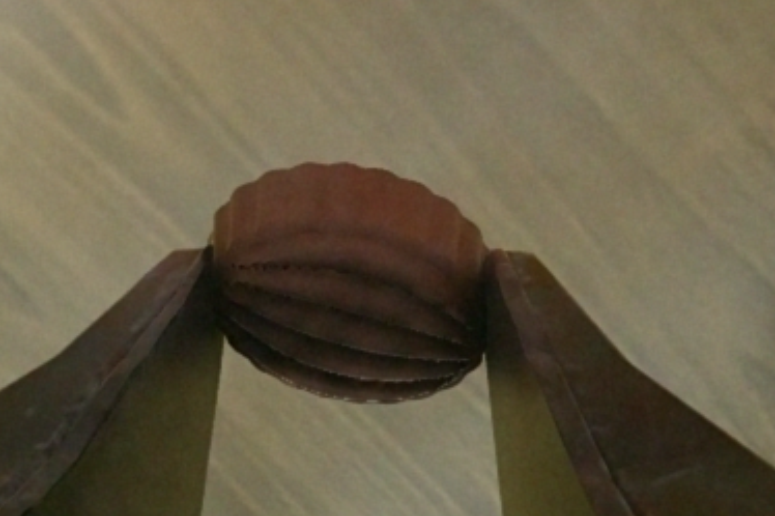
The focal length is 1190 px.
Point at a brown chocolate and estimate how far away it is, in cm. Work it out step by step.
Pixel: (338, 311)
Edge pixels: (213, 277), (484, 288)
Apparent size = √((484 − 213)² + (288 − 277)²) = 271 px
Physical size ≈ 3.2 cm
Depth = focal length × physical size ÷ apparent size = 1190 × 3.2 ÷ 271 = 14.1 cm
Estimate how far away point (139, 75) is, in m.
0.274
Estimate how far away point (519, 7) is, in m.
0.257
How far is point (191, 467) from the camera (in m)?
0.132
